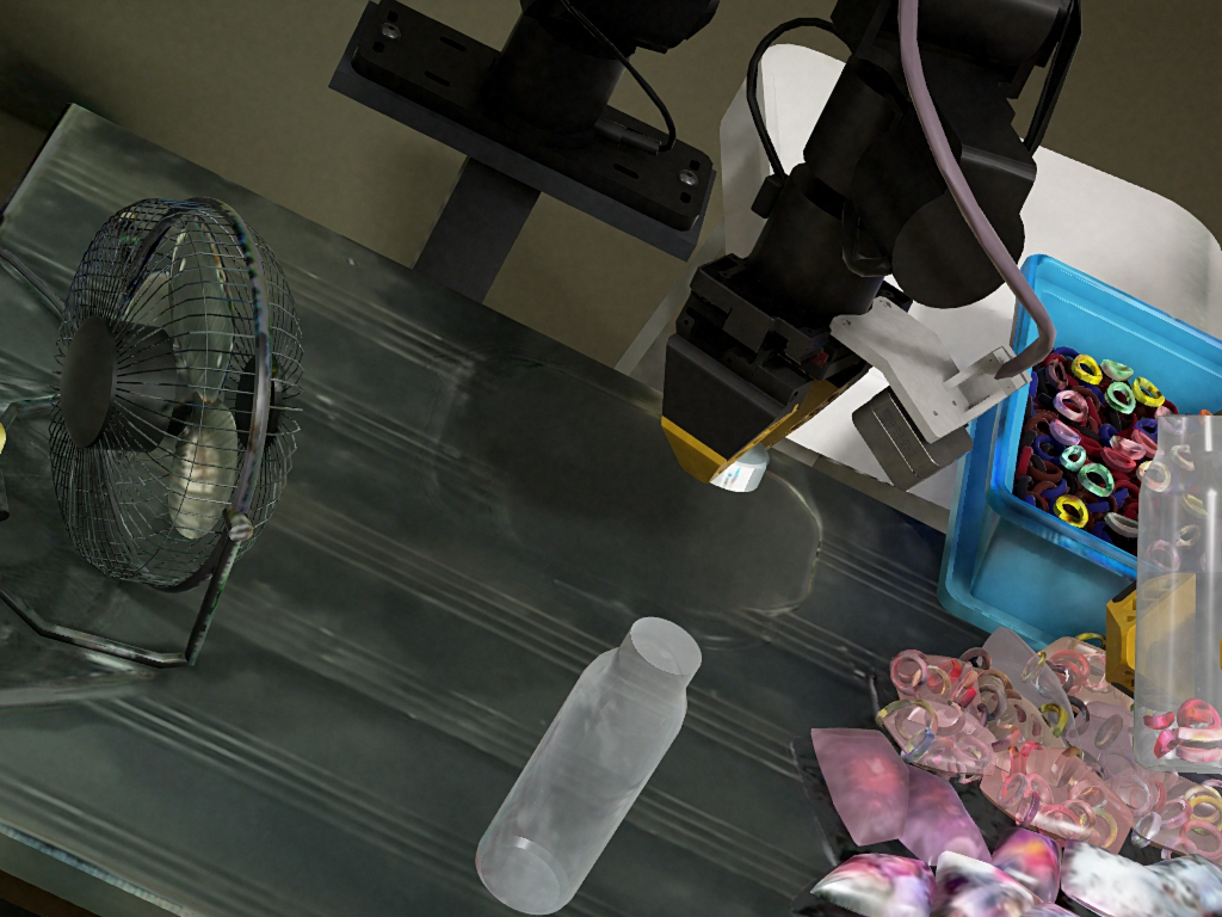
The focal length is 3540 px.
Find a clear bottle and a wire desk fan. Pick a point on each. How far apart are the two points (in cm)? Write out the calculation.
Clear bottle: pixel (584, 802), depth ≈ 141.5 cm
Wire desk fan: pixel (106, 394), depth ≈ 143.2 cm
Difference in the image plane ≈ 25.3 cm
Depth difference = 143.2 - 141.5 = 1.7 cm
Distance = √(difference in the image plane² + depth difference²) = √(25.3² + 1.7²) = 25.4 cm
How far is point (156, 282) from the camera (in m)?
1.50
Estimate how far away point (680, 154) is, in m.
1.90
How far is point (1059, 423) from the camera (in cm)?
182.5
